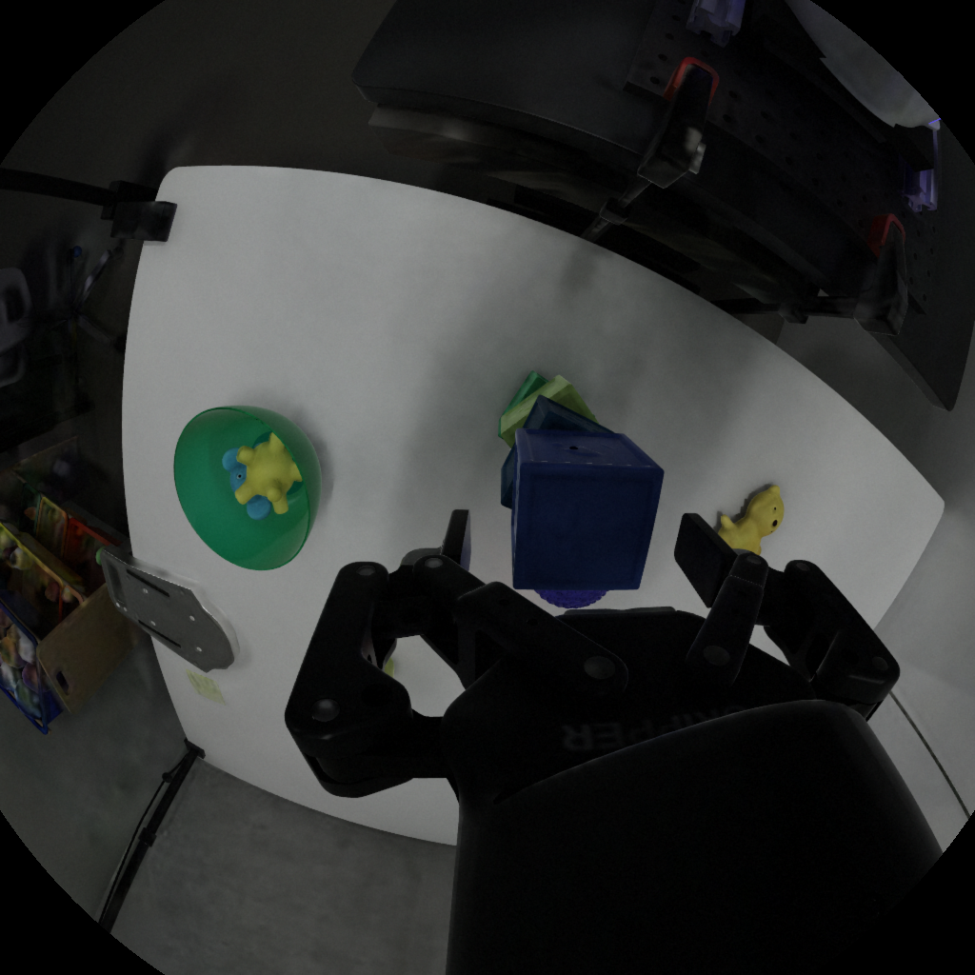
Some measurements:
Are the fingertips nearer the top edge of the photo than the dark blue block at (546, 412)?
no
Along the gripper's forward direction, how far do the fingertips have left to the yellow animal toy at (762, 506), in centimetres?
16.9 cm
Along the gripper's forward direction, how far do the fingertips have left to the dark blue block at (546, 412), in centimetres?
3.9 cm
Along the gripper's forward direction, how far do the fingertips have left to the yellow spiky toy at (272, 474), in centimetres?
12.6 cm
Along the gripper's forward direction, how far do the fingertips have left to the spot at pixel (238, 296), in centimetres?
19.5 cm
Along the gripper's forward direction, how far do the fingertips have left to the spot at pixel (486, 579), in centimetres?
19.9 cm
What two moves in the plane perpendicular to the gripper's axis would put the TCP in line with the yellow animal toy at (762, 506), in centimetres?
23.6 cm right, 6.9 cm down
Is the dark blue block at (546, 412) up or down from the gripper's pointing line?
up
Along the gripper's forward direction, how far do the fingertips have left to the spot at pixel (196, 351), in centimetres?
19.6 cm
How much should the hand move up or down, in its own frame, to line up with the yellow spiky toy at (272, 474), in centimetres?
2.6 cm down
